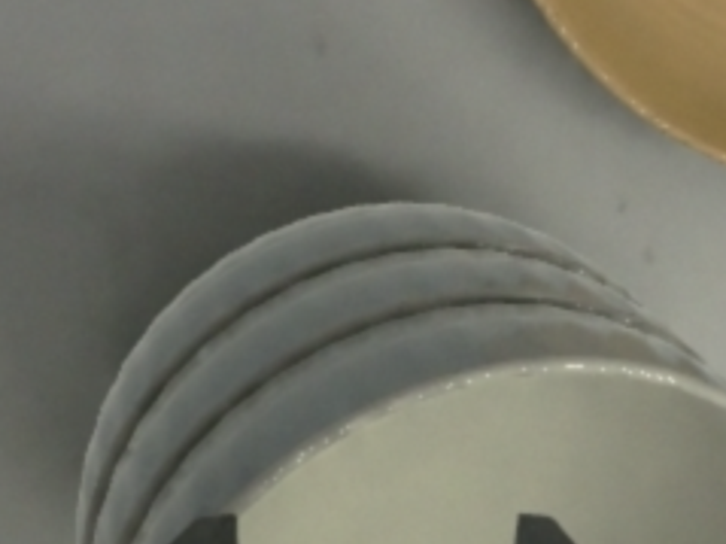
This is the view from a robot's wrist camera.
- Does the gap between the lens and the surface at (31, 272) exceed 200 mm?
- Yes.
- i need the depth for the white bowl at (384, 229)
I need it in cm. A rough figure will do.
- Approximately 24 cm.
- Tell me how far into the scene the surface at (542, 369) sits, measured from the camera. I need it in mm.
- Approximately 187 mm.
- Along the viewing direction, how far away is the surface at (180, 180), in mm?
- Approximately 287 mm.
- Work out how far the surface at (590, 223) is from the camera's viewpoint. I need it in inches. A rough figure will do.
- Approximately 12 in.
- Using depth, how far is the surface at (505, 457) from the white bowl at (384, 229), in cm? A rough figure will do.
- Approximately 5 cm.
